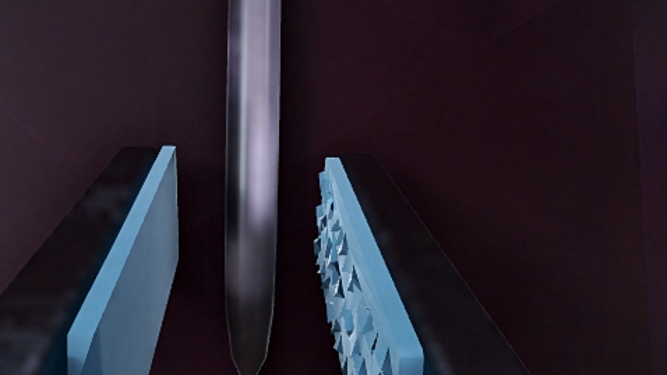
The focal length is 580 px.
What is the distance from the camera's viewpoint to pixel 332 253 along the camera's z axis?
0.262 ft

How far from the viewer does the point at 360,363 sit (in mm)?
58

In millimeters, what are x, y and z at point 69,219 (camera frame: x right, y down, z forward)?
(-30, 4, 63)

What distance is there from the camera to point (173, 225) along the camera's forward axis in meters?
0.090

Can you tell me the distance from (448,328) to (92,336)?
2.9 cm

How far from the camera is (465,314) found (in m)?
0.052

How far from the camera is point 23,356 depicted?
0.131 ft

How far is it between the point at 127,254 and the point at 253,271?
0.124 ft

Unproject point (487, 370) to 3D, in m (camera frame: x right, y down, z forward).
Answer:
(0.011, 0.014, 0.044)

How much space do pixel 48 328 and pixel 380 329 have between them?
28 millimetres

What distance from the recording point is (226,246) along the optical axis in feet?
0.311

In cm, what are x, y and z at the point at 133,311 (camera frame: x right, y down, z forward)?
(-2.1, 1.3, 5.8)

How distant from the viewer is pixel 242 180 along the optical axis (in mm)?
93

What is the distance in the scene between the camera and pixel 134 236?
60 millimetres

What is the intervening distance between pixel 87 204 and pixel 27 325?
0.085 feet

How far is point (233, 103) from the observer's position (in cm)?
9.6

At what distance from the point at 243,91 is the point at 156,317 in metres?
0.040

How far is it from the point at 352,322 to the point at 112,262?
2.7 centimetres
